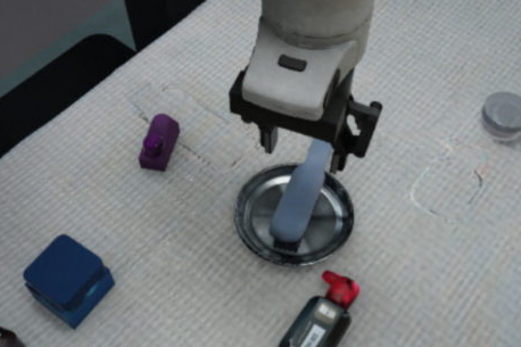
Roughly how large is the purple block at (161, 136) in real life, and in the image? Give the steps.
Actual size ≈ 7.1 cm
Edge pixels: (149, 169), (169, 116)
Size in the image = sqrt((169 - 149)^2 + (169 - 116)^2) = 57 px
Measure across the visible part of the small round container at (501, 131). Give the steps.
Actual size ≈ 4.9 cm
Edge pixels: (478, 123), (515, 137)
Size in the image = sqrt((515 - 478)^2 + (137 - 123)^2) = 40 px
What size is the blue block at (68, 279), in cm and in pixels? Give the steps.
Actual size ≈ 8.3 cm
Edge pixels: (39, 254), (97, 304)
Size in the image = sqrt((97 - 39)^2 + (304 - 254)^2) = 77 px
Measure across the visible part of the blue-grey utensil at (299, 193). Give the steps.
Actual size ≈ 3.9 cm
Edge pixels: (285, 188), (317, 201)
Size in the image = sqrt((317 - 285)^2 + (201 - 188)^2) = 35 px
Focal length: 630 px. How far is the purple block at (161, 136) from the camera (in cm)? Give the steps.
Depth = focal length * actual size / size in the image = 630 * 7.1 / 57 = 78.5 cm
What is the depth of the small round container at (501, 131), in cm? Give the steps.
Depth = focal length * actual size / size in the image = 630 * 4.9 / 40 = 77.2 cm
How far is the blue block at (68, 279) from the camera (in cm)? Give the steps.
Depth = focal length * actual size / size in the image = 630 * 8.3 / 77 = 67.9 cm
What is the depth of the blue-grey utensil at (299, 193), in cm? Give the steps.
Depth = focal length * actual size / size in the image = 630 * 3.9 / 35 = 70.2 cm
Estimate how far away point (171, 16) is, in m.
1.184
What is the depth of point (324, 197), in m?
0.774
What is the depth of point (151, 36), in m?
1.284
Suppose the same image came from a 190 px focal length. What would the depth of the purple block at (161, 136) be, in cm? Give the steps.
Depth = focal length * actual size / size in the image = 190 * 7.1 / 57 = 23.7 cm
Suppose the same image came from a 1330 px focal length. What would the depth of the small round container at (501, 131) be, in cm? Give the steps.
Depth = focal length * actual size / size in the image = 1330 * 4.9 / 40 = 162.9 cm
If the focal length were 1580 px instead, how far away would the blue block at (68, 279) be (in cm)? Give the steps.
Depth = focal length * actual size / size in the image = 1580 * 8.3 / 77 = 170.3 cm
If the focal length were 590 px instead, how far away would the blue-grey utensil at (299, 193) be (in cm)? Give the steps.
Depth = focal length * actual size / size in the image = 590 * 3.9 / 35 = 65.7 cm
